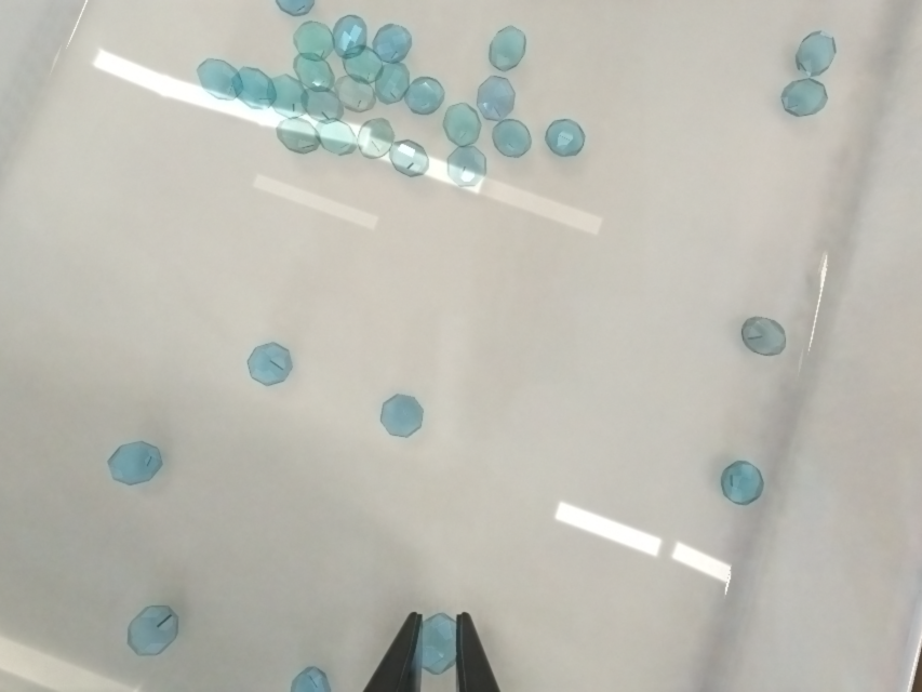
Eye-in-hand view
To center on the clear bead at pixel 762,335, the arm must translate right.
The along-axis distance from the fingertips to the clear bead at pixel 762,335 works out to 5 mm.
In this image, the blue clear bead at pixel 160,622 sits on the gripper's left.
